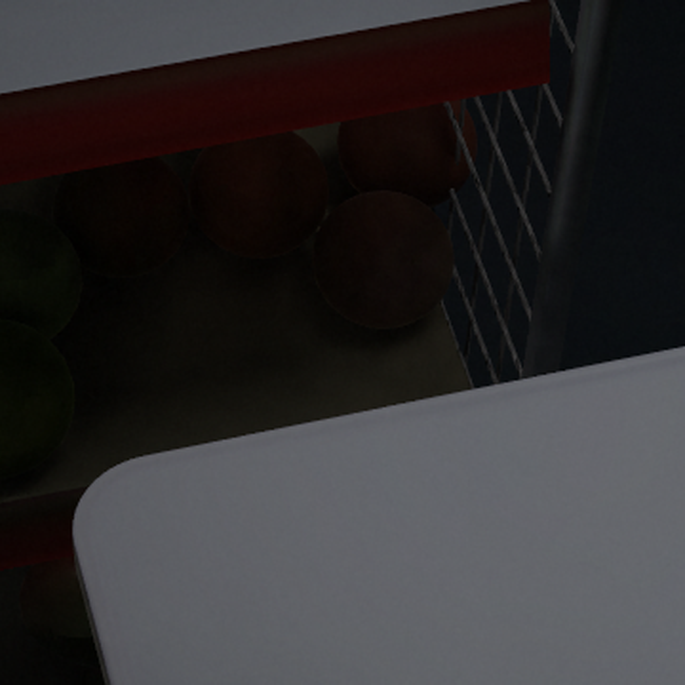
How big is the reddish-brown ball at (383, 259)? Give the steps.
Actual size ≈ 7.7 cm
Edges: (333, 209), (433, 309)
Apparent size = sqrt((433 - 333)^2 + (309 - 209)^2) = 141 px
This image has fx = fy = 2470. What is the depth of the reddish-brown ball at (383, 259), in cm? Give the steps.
Depth = focal length * actual size / apparent size = 2470 * 7.7 / 141 = 134.9 cm
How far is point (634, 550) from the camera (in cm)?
90.3
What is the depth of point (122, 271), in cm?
133.9
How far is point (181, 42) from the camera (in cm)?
104.2
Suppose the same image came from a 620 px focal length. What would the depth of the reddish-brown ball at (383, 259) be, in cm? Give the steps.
Depth = focal length * actual size / apparent size = 620 * 7.7 / 141 = 33.9 cm
